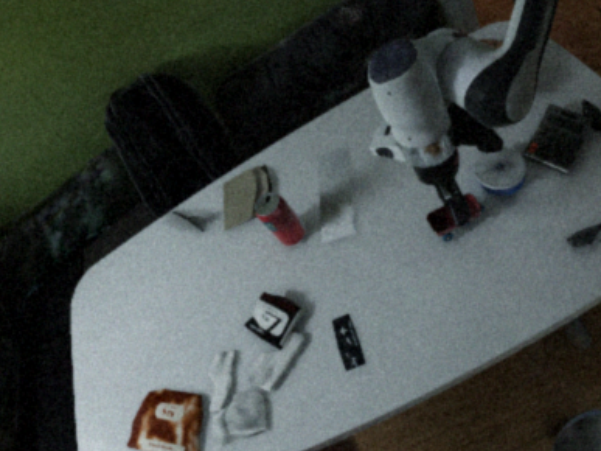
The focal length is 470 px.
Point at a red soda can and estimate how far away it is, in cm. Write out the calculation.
Position in the image: (283, 227)
Opposite edges: (259, 195), (300, 241)
Apparent size = sqrt((300 - 259)^2 + (241 - 195)^2) = 62 px
Actual size: about 13.0 cm
Distance = focal length * actual size / apparent size = 470 * 13.0 / 62 = 98.5 cm
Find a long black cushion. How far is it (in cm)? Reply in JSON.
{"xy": [339, 69], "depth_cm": 146.0}
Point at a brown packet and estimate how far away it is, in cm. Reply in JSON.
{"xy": [163, 428], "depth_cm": 94.4}
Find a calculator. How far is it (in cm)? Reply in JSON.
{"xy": [553, 132], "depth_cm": 79.4}
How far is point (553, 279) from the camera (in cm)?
70.7
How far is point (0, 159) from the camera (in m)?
1.597
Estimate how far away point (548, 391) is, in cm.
125.7
